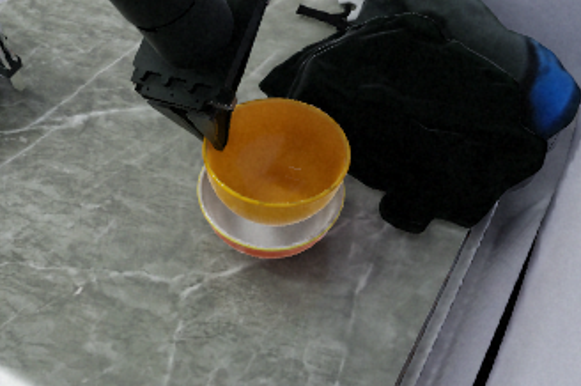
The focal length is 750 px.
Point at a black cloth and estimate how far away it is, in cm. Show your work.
Position in the image: (387, 84)
Edges: (338, 32), (497, 200)
Size in pixels = √((497 − 338)² + (200 − 32)²) = 231 px
True size ≈ 21.6 cm
Depth = focal length × true size / size in pixels = 750 × 21.6 / 231 = 70.1 cm
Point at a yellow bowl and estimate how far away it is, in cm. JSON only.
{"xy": [263, 172], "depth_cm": 61.7}
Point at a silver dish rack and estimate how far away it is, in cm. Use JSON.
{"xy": [4, 64], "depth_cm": 68.2}
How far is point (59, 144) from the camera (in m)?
0.708
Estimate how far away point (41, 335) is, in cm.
60.6
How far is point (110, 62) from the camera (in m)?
0.760
